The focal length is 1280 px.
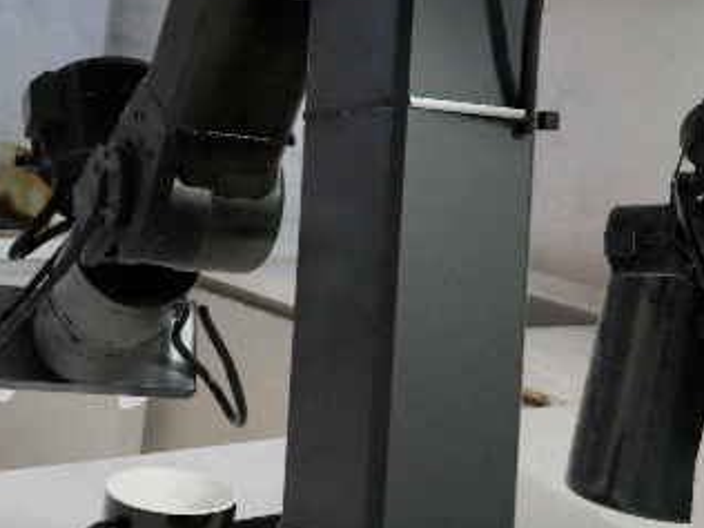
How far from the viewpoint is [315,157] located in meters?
0.380

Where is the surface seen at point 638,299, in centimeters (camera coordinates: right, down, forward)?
(24.8, 3.1, 110.2)

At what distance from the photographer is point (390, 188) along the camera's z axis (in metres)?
0.345

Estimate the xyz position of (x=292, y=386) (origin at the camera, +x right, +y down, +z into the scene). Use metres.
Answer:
(-0.017, 0.036, 0.384)

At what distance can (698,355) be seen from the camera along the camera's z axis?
108.7 cm

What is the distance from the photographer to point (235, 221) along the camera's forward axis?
501 mm

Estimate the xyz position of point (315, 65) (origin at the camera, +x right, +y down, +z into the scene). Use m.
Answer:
(-0.011, -0.059, 0.384)

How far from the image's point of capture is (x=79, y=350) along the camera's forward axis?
1.987 feet

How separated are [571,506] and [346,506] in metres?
1.015

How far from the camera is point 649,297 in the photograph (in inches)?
43.12

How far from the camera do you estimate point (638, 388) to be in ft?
3.603

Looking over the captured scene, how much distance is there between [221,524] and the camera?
2.854 feet

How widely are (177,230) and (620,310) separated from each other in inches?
27.38

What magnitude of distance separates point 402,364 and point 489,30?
0.318 ft

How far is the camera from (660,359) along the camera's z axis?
42.93 inches
